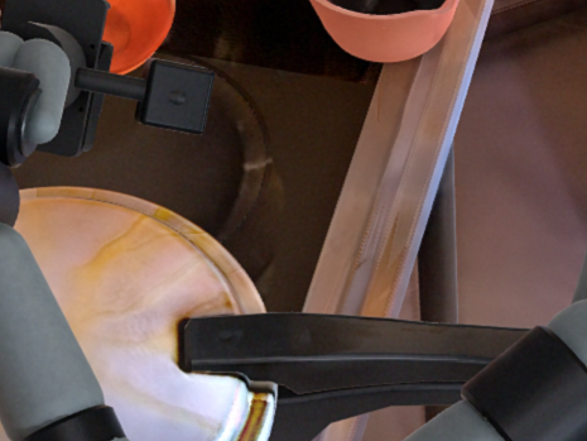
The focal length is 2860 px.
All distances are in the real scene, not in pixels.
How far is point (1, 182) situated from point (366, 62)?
77.6 cm

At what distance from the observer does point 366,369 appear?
1877 mm

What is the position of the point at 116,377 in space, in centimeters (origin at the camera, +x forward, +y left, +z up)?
(186.0, 11.5, -10.2)

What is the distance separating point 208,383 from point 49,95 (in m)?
0.254

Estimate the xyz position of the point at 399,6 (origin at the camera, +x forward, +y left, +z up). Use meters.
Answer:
(2.325, -0.086, 0.174)

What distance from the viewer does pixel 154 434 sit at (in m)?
1.839

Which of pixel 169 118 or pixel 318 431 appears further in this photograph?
pixel 318 431

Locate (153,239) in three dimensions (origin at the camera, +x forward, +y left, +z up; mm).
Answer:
(1933, 95, -13)

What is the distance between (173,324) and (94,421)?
0.259m

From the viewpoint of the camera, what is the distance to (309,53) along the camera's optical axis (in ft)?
7.903

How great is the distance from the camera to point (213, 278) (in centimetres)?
191.3

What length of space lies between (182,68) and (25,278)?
197 millimetres

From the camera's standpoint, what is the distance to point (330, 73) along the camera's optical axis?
2424mm

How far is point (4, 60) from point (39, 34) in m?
0.035

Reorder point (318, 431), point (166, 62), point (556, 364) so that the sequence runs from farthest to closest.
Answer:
1. point (318, 431)
2. point (166, 62)
3. point (556, 364)

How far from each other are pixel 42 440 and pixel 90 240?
12.75 inches

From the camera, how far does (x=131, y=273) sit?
1.912 metres

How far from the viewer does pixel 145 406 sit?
72.79 inches

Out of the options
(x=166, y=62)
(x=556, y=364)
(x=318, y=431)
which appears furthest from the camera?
(x=318, y=431)

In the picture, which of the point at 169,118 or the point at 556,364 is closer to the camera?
the point at 556,364

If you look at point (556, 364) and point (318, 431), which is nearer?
point (556, 364)

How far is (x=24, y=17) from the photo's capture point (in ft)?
5.925

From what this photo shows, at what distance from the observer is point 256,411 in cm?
186.7
